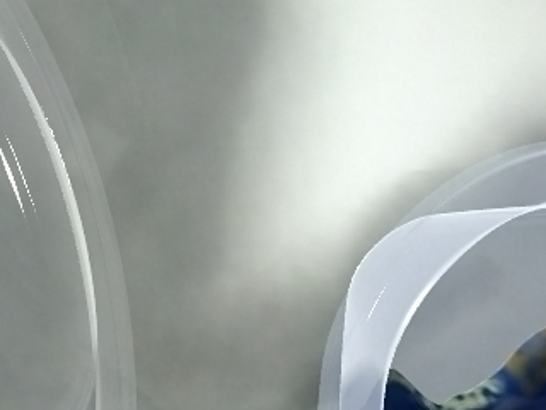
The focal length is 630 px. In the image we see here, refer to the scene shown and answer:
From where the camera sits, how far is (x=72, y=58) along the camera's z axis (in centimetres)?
17.7

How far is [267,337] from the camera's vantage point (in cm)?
18.8

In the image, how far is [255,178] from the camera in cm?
18.4

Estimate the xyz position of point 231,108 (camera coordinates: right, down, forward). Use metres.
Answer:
(-0.012, -0.028, 0.182)

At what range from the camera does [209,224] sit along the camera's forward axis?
0.18 meters

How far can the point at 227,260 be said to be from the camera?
18.5cm

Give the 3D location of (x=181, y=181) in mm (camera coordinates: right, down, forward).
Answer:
(-26, -7, 182)

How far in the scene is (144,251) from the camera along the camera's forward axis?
0.598ft

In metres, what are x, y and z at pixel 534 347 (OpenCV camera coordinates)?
(0.059, 0.032, 0.141)

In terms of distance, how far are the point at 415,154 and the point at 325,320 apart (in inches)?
2.23

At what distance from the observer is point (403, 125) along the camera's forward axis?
0.19 metres

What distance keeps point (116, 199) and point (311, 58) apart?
0.07 meters

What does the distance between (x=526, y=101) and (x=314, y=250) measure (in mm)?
81

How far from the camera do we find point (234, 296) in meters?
0.19

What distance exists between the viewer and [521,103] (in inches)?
7.55
